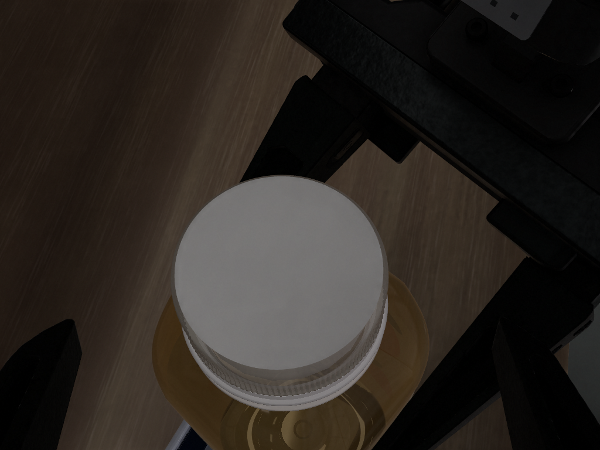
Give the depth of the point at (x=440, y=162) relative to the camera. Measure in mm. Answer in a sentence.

It's about 461 mm away.

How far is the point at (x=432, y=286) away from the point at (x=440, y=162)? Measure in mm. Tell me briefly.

Somewhere around 94 mm.

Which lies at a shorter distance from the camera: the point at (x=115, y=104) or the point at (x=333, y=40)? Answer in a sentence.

I'd say the point at (x=333, y=40).

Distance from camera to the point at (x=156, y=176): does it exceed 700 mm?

nope

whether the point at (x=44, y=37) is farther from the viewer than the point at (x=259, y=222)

yep

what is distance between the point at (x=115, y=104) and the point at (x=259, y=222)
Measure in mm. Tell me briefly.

Close to 395 mm.

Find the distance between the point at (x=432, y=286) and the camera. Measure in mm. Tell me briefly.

421 mm or so.

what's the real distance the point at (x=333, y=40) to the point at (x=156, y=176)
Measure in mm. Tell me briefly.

roughly 315 mm

